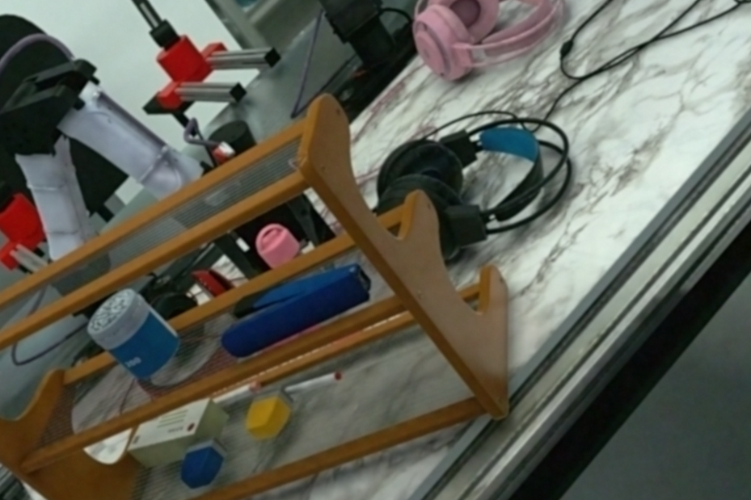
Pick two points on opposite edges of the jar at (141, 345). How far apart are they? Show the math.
Actual size ≈ 6.2 cm
Opposite edges: (122, 365), (165, 322)
Apparent size = √((165 − 122)² + (365 − 322)²) = 61 px
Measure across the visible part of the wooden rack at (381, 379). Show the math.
Actual size ≈ 30.0 cm
Opposite edges: (135, 214), (291, 482)
Apparent size = √((291 − 135)² + (482 − 214)²) = 310 px
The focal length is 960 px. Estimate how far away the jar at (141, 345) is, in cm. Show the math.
Distance = focal length × actual size ÷ apparent size = 960 × 6.2 ÷ 61 = 97.6 cm
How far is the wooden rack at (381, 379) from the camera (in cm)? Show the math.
Distance = focal length × actual size ÷ apparent size = 960 × 30.0 ÷ 310 = 92.9 cm
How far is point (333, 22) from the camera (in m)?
1.498
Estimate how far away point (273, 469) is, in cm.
96.9
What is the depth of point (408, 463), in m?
0.890
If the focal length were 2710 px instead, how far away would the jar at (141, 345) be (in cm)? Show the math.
Distance = focal length × actual size ÷ apparent size = 2710 × 6.2 ÷ 61 = 275.4 cm
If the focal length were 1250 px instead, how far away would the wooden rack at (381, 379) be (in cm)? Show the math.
Distance = focal length × actual size ÷ apparent size = 1250 × 30.0 ÷ 310 = 121.0 cm
